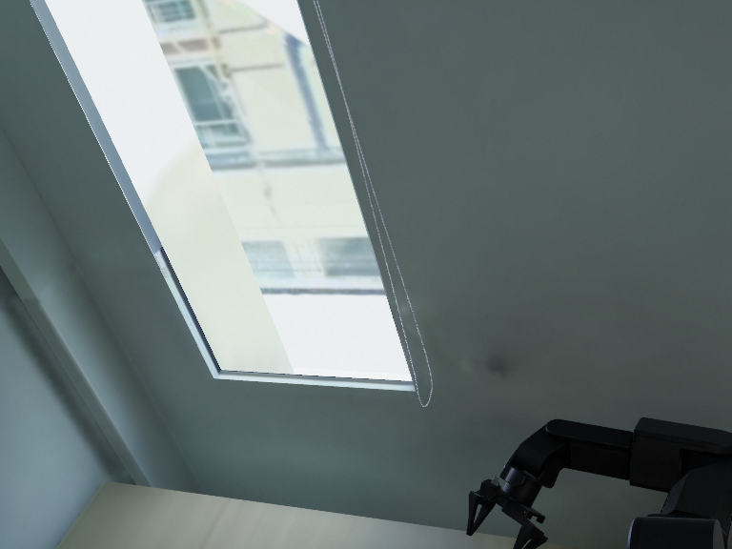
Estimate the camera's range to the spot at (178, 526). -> about 1.90 metres
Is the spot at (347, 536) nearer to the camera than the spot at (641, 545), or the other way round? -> the spot at (641, 545)
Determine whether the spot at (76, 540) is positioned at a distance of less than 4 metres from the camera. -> yep
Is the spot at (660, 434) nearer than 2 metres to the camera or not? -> yep
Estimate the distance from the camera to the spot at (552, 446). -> about 1.47 metres
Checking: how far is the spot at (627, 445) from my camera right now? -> about 1.43 metres
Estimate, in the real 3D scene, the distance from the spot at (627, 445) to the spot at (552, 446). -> about 0.13 metres
